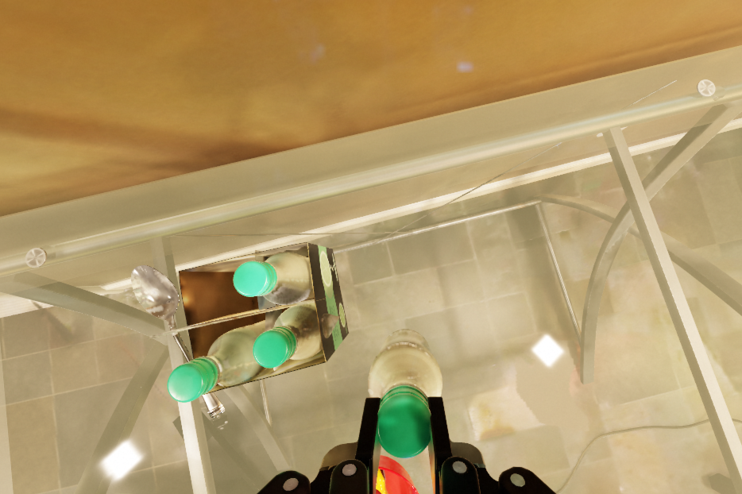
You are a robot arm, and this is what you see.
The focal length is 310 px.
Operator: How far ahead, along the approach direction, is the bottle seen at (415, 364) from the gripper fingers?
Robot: 3.7 centimeters.
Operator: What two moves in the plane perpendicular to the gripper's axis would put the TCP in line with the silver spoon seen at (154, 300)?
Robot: Left by 29.9 centimeters / down by 1.3 centimeters.
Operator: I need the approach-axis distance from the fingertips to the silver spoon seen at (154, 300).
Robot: 22.1 centimeters.
